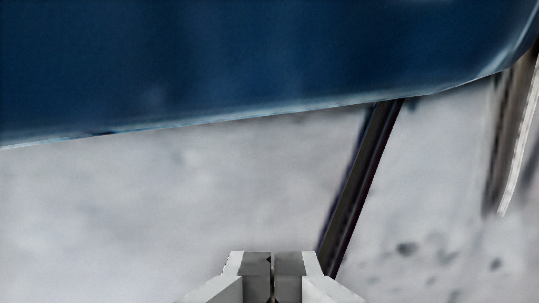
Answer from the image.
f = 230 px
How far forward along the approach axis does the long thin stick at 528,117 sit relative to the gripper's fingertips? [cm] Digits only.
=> 0.9
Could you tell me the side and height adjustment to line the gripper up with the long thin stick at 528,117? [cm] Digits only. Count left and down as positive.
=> [-9.9, -5.7]
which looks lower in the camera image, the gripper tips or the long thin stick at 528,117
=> the gripper tips
